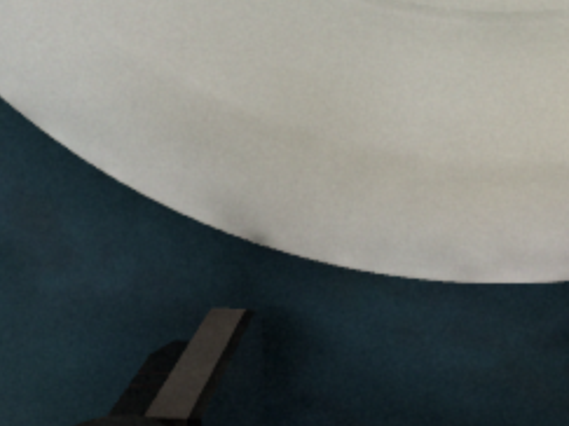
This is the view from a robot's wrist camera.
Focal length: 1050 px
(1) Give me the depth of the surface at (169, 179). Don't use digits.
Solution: One hundred fifty-three millimetres
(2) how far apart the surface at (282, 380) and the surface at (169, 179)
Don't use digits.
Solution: Thirty-seven millimetres
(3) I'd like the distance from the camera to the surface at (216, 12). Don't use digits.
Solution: One hundred thirty-five millimetres
